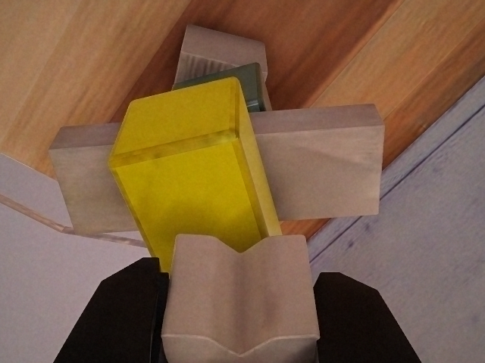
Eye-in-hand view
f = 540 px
what's the side-to-side gap from the fingers to the wooden block @ [203, 46]
[cm]
left 1.3

how far do I still have to push forward to be even with the wooden block @ [203, 46]
[cm] Number only.
10.6

